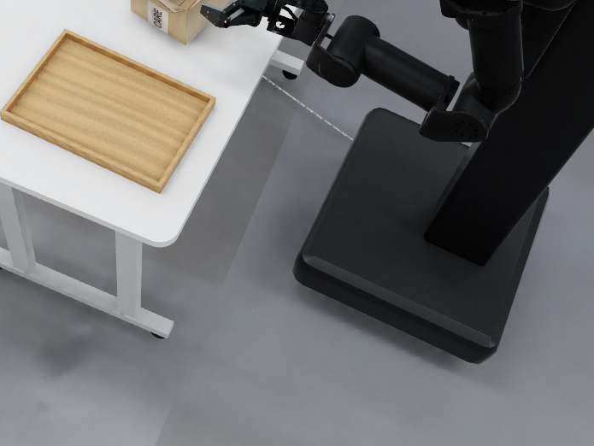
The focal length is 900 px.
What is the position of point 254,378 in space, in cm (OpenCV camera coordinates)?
(-11.1, 40.5, 234.2)

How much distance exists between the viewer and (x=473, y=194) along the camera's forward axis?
2120mm

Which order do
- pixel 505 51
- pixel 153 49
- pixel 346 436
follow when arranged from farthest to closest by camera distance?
pixel 346 436 > pixel 153 49 > pixel 505 51

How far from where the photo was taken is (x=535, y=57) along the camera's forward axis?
1.677 m

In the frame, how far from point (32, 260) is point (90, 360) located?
293mm

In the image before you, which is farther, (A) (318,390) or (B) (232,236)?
(B) (232,236)

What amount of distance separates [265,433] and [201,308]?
1.233ft

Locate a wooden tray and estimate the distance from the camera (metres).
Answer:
[62,38], 1.756 metres

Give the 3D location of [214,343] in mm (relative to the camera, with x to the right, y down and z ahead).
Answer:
(-218, 316, 2370)

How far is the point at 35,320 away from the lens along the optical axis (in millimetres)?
2316

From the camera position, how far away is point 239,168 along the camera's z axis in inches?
103.74

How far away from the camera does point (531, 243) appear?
242.5cm

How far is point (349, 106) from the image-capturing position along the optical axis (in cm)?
281.1

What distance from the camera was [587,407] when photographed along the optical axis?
8.085 feet

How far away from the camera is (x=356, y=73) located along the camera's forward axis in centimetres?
162.6

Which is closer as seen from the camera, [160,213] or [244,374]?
[160,213]

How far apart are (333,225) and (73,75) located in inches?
33.64

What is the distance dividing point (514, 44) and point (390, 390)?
46.54 inches
